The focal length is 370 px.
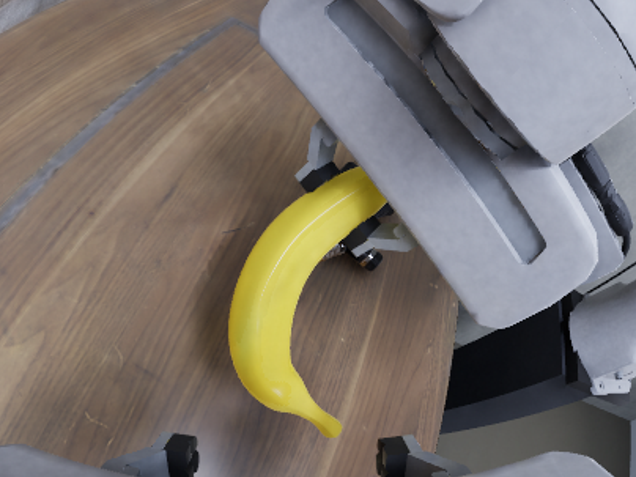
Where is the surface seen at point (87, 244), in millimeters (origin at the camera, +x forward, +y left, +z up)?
(290, 204, -11)

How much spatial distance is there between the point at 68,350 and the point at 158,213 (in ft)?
0.510

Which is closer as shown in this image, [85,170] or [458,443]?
[85,170]

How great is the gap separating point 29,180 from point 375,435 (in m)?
0.410

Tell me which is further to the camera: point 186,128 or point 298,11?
point 186,128

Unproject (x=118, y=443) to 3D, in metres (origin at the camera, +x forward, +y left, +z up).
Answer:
(0.227, 0.145, -0.160)

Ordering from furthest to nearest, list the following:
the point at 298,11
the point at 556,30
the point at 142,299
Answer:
the point at 142,299 → the point at 298,11 → the point at 556,30

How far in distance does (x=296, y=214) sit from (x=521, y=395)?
578mm

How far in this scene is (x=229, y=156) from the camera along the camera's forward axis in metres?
0.408

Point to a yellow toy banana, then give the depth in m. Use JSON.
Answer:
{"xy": [271, 292], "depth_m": 0.188}

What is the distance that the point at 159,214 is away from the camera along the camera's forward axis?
337 mm

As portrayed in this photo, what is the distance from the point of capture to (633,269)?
95.3 cm

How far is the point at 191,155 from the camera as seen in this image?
387 millimetres

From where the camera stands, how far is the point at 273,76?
0.521 metres

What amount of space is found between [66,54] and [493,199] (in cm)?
52.2

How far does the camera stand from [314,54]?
0.514 feet

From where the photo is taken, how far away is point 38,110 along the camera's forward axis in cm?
32.3

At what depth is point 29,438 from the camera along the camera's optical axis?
194mm
